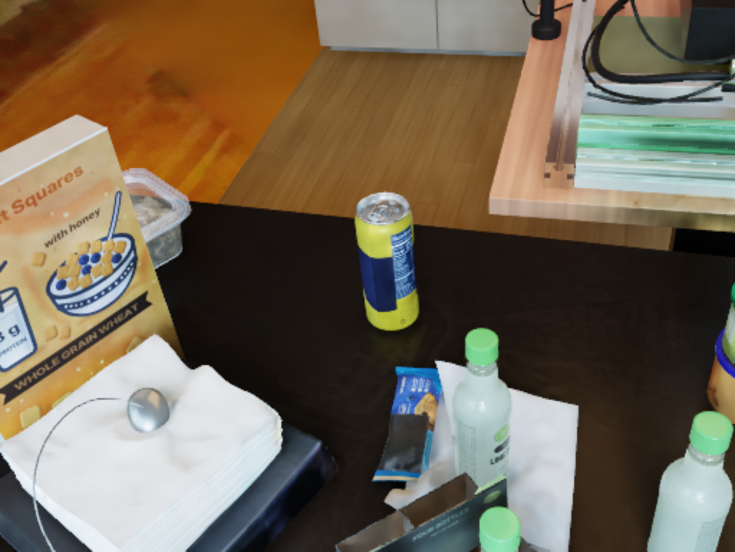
**Let me know the depth of the surface at [625, 337]. In m, please.**
0.861

**If I'm looking through this camera, how far away is the snack packet near [408, 443]? In m, please.**
0.763

**which one is more distant the bottle near [682, 523] or the black tray near [297, 463]**
black tray

**The surface at [78, 467]: more than 0.44 meters from the lens or not?**
Yes

**Is the surface at [681, 216] farther from the camera than the surface at [491, 176], or is it the other way around?**
surface at [491, 176]

